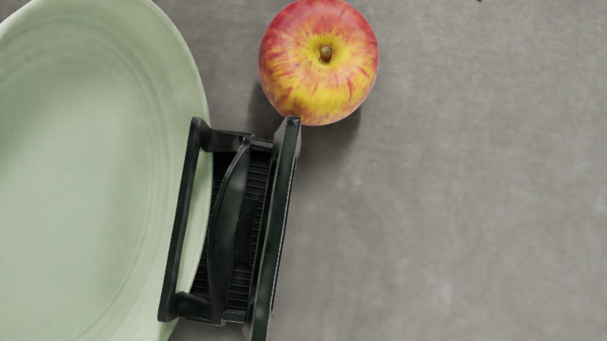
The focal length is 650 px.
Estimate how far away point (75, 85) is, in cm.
29.5
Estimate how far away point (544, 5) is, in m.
0.419
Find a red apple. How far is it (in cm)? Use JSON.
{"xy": [336, 67], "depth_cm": 35.0}
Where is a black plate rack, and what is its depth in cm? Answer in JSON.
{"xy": [251, 178], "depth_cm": 39.2}
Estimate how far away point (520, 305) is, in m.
0.396
